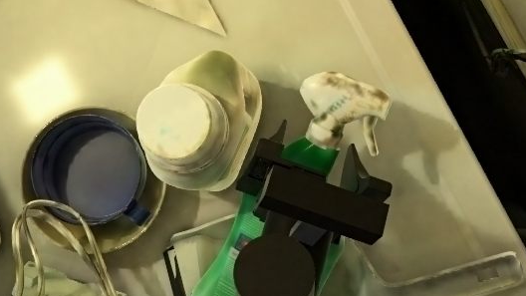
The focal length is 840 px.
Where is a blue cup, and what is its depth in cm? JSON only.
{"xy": [105, 161], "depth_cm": 84.7}
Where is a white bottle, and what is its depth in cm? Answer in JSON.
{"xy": [243, 122], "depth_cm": 73.4}
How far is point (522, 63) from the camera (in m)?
0.910
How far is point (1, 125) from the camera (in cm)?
87.7
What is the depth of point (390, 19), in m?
0.871
